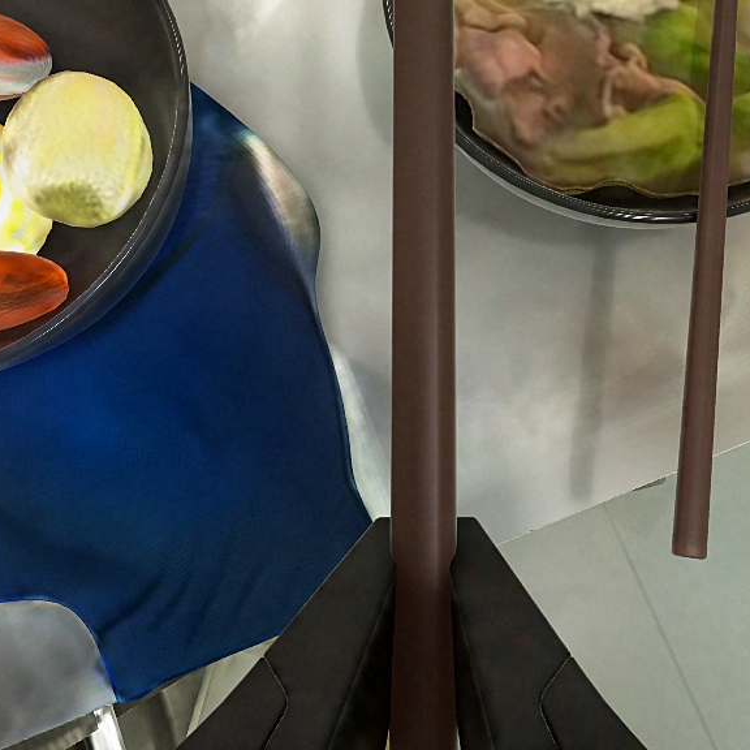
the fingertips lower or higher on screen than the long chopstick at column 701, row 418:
Lower
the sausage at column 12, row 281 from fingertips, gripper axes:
Left by 16.4 cm, then down by 1.4 cm, then forward by 17.0 cm
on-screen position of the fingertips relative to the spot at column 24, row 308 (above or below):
Below
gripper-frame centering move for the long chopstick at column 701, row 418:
Right by 8.1 cm, then down by 3.3 cm
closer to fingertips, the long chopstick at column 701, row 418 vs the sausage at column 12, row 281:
The long chopstick
